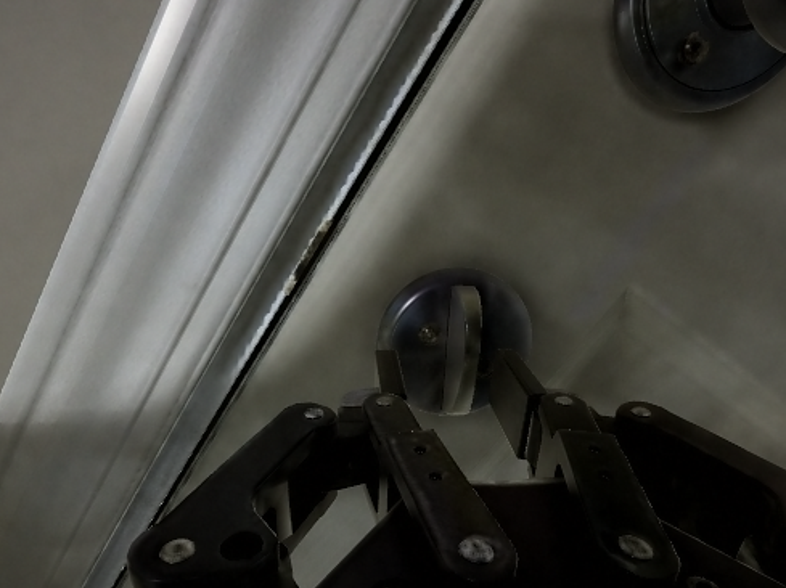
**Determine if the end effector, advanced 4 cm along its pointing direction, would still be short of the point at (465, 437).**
no

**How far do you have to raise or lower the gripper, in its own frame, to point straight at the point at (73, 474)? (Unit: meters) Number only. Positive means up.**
-0.041

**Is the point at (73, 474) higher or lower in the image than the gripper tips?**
lower

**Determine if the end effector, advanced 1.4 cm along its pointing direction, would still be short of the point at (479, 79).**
yes

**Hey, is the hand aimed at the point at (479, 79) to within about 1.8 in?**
no

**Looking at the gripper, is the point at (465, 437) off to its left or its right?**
right

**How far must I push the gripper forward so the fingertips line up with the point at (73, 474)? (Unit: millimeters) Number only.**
7

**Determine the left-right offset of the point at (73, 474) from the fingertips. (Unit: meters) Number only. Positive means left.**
+0.144

